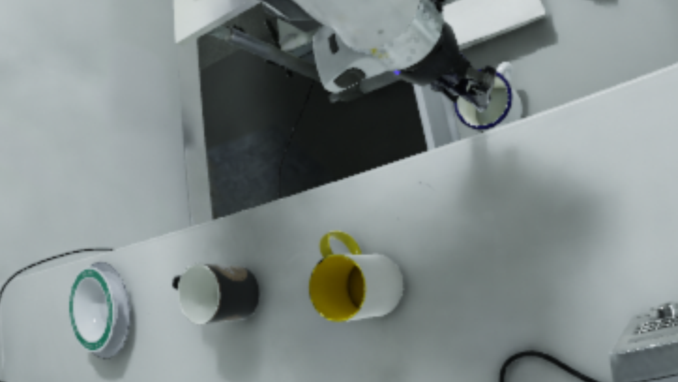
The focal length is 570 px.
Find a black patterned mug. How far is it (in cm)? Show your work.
Location: (195, 283)
Edges: (177, 293), (259, 293)
Size in the image = 259 − 177 = 82 px
True size ≈ 12.5 cm
Depth = focal length × true size ÷ size in the image = 570 × 12.5 ÷ 82 = 86.9 cm
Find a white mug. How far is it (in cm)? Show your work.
Location: (353, 283)
Edges: (333, 321), (367, 254)
Size in the image = √((367 − 333)² + (321 − 254)²) = 75 px
True size ≈ 9.3 cm
Depth = focal length × true size ÷ size in the image = 570 × 9.3 ÷ 75 = 70.7 cm
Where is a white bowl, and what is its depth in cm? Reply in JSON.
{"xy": [98, 296], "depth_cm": 107.5}
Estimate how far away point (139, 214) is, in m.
1.905
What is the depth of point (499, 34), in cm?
90.2
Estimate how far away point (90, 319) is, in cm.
106.1
